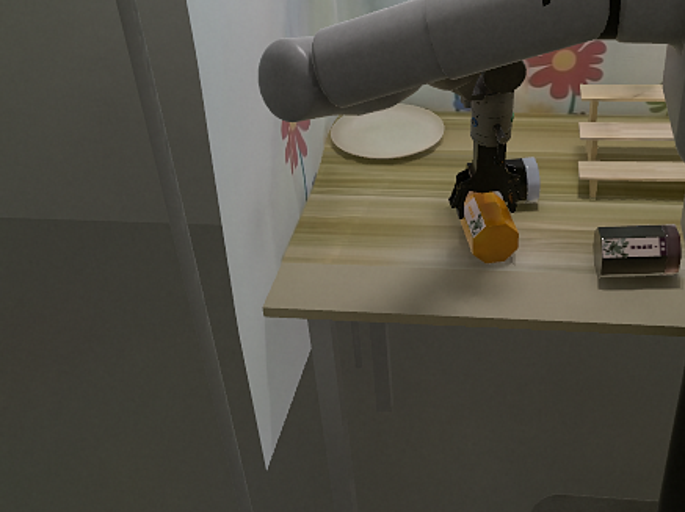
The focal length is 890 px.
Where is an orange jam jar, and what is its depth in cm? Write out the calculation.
Pixel: (485, 216)
Endpoints: (465, 235), (512, 218)
Size in the image = √((512 − 465)² + (235 − 218)²) = 50 px
Real size ≈ 7.5 cm
Distance = focal length × real size / size in the image = 890 × 7.5 / 50 = 133.5 cm
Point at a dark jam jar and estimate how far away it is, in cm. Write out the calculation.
Pixel: (649, 243)
Endpoints: (592, 251), (667, 251)
Size in the image = 667 − 592 = 75 px
Real size ≈ 10.6 cm
Distance = focal length × real size / size in the image = 890 × 10.6 / 75 = 125.8 cm
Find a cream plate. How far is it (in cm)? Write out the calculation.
Pixel: (405, 137)
Endpoints: (335, 145), (442, 121)
Size in the image = √((442 − 335)² + (145 − 121)²) = 110 px
Real size ≈ 21.2 cm
Distance = focal length × real size / size in the image = 890 × 21.2 / 110 = 171.5 cm
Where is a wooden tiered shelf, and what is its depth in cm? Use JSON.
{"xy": [657, 129], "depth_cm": 148.3}
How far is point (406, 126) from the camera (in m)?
1.703
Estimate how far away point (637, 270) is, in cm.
127.4
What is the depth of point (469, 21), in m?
0.842
